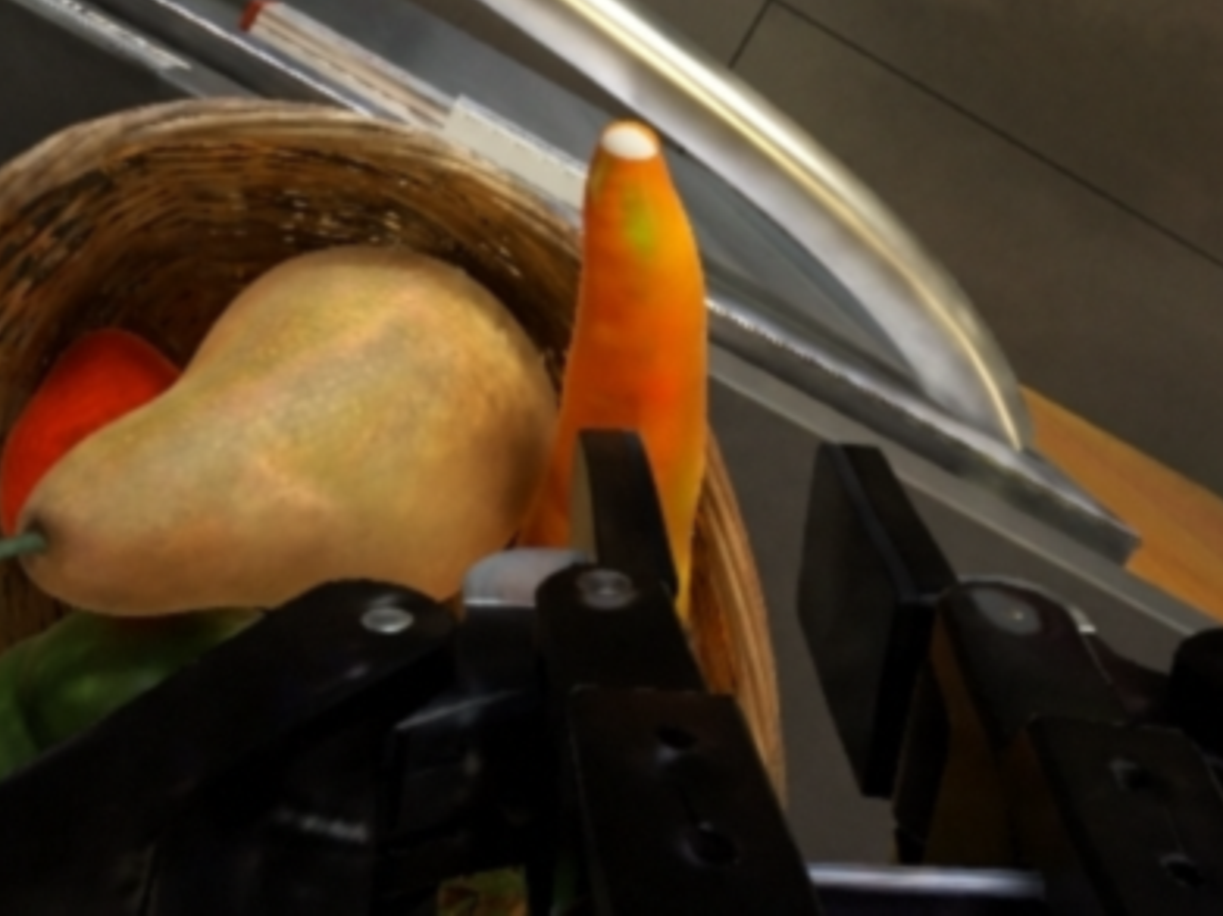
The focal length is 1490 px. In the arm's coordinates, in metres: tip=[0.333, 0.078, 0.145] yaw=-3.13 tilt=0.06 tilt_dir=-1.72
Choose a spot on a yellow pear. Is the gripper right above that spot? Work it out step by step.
Yellow pear: pixel (279, 445)
Where the gripper would land: (658, 388)
Error right in the picture ≈ -0.055 m
Error up in the picture ≈ -0.011 m
Picture right, in the arm's axes = (cos(yaw), sin(yaw)) = (cos(-3.13), sin(-3.13)) = (-1.000, -0.012)
Picture up, in the arm's axes = (-sin(yaw), cos(yaw)) = (0.012, -1.000)
Move = error right × picture right + error up × picture up = -0.055 × (-1.000, -0.012) + (-0.011) × (0.012, -1.000) = (0.055, 0.012) m
New position = tip + move = (0.333, 0.078) + (0.055, 0.012) = (0.388, 0.090) m
Distance to move = √(0.055² + 0.012²) = 0.056 m
Lined up (within 0.02 m)? 0.056 ≥ 0.02, so no
